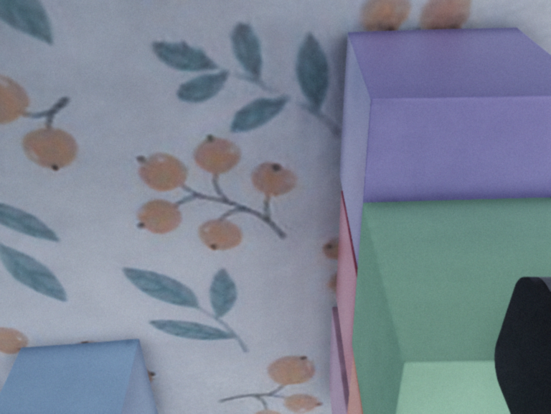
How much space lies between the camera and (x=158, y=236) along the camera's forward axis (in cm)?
28.7

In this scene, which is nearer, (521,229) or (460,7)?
(521,229)

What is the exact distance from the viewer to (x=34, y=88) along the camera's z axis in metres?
0.240

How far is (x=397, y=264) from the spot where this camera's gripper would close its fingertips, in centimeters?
8.1

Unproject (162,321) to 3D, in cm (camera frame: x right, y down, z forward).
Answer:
(-6.5, 6.6, 32.1)

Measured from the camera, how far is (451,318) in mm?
144

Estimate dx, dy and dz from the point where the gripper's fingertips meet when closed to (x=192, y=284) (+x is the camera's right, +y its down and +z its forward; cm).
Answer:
(-4.0, 2.9, 21.3)

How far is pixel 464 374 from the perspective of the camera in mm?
134

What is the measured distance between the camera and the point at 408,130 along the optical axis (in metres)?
0.175

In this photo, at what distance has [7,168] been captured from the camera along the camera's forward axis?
0.262 metres

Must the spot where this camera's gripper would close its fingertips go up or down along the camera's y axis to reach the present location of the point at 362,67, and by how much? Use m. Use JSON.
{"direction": "up", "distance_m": 0.062}

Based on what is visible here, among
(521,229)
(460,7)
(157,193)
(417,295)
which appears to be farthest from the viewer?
(157,193)

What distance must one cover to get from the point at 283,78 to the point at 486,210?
0.339 feet

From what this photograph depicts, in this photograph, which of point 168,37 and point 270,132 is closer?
point 168,37

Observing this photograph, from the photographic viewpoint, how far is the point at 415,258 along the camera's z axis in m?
0.164

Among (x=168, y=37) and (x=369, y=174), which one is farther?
(x=168, y=37)

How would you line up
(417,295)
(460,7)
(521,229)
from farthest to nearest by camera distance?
1. (460,7)
2. (521,229)
3. (417,295)

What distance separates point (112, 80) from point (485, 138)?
154 millimetres

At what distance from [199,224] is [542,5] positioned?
0.182 m

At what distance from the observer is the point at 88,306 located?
313mm

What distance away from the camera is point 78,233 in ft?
0.931

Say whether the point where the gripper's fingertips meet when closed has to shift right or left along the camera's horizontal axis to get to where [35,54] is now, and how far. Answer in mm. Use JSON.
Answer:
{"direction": "left", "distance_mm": 94}

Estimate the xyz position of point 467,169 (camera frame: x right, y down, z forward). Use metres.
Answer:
(0.063, -0.012, 0.183)

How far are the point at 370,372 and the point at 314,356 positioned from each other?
16.1cm

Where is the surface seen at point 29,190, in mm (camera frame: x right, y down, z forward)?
(-120, -8, 269)

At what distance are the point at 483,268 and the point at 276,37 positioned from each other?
0.127 m

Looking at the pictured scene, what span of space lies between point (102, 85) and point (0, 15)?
0.047 m
